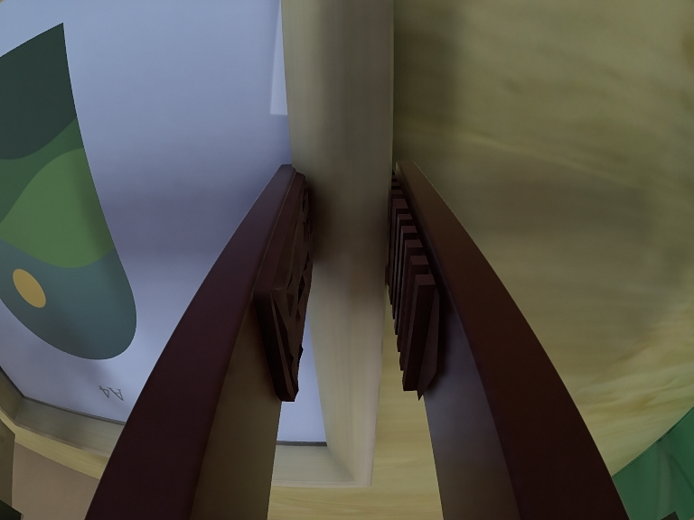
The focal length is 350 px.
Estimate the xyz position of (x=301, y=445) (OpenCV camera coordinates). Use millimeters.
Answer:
(-20, 81, 137)

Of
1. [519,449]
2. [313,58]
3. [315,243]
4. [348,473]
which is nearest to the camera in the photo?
[519,449]

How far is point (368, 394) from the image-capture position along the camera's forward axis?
9.2cm

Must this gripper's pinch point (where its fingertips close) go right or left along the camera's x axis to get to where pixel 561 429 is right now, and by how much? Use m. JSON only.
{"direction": "right", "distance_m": 0.016}

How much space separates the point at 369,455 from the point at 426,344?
0.313ft

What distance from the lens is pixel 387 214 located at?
6.2 centimetres

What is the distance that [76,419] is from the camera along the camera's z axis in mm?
137

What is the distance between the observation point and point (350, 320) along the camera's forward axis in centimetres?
7.7

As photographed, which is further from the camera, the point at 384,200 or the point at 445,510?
the point at 384,200

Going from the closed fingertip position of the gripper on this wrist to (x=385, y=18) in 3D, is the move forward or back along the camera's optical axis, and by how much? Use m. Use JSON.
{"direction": "back", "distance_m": 0.035}

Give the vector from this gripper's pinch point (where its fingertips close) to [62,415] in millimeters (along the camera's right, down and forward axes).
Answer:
(-160, 99, 59)

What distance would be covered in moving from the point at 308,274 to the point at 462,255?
35mm

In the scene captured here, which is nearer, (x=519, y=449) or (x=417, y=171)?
(x=519, y=449)

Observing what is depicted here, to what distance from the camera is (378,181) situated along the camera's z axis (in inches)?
2.32

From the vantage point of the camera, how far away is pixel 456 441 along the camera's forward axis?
0.102 feet

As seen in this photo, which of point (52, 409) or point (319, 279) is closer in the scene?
point (319, 279)

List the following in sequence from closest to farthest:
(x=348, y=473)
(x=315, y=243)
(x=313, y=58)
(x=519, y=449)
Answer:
(x=519, y=449) → (x=313, y=58) → (x=315, y=243) → (x=348, y=473)

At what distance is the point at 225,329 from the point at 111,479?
0.017 meters

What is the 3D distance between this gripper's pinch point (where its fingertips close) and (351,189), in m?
0.019

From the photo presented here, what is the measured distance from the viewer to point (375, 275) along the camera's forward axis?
70mm

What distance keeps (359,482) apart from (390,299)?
11.2cm

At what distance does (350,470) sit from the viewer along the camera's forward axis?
12.8 centimetres

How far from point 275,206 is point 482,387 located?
41 mm

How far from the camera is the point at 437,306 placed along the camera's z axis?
3.7 centimetres

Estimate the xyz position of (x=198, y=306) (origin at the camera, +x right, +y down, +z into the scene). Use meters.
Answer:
(-0.015, 0.005, 0.034)

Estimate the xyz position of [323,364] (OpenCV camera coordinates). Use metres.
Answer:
(-0.007, 0.030, 0.099)
